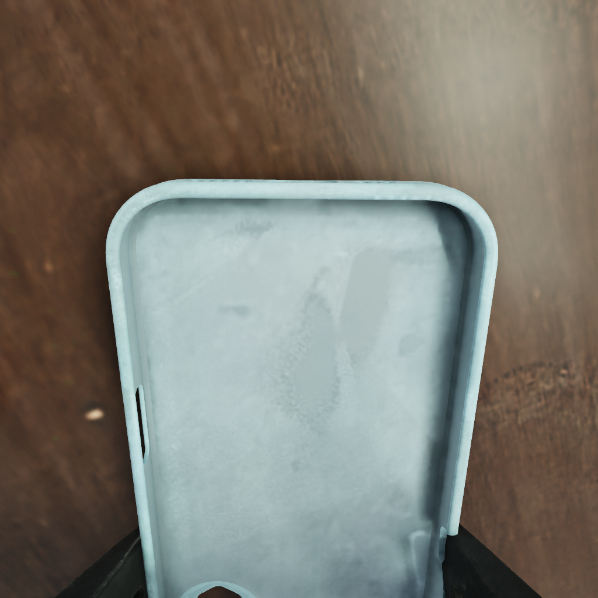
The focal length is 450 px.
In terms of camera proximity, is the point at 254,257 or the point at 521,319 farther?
the point at 521,319

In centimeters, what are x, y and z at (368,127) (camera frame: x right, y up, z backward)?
(1.7, 4.2, -11.1)

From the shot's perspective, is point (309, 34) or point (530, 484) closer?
point (309, 34)

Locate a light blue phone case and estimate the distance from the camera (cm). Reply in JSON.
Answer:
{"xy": [367, 412], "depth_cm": 10.8}

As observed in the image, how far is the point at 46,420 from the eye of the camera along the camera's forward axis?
13.2 cm

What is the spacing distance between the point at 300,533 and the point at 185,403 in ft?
0.156

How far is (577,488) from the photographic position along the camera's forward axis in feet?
0.522

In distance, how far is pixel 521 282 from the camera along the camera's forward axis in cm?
12.9

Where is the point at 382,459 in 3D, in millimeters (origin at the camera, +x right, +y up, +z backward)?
(21, -40, -112)

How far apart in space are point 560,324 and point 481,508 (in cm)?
7.1

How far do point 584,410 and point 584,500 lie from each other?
0.039 metres

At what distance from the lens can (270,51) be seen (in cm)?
10.4

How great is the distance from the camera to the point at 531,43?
0.108 m

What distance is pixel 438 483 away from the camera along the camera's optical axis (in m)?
0.114

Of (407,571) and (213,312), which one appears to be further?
(407,571)

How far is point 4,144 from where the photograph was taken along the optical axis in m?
0.106

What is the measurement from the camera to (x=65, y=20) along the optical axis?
0.098m

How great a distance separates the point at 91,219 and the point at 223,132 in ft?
0.130
